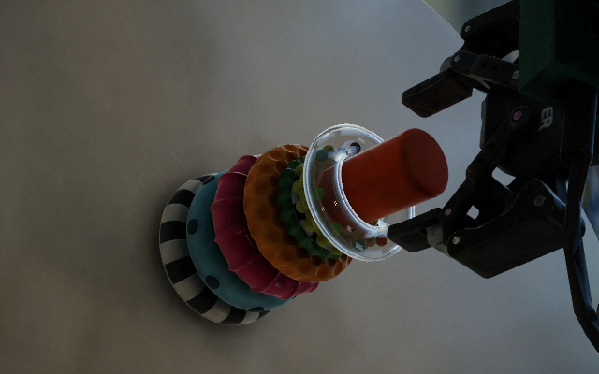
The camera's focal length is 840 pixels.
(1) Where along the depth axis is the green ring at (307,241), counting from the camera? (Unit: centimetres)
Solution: Approximately 49.2 centimetres.
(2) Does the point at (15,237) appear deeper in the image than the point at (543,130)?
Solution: yep
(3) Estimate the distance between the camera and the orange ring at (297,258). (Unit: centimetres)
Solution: Somewhere near 49.6 centimetres.
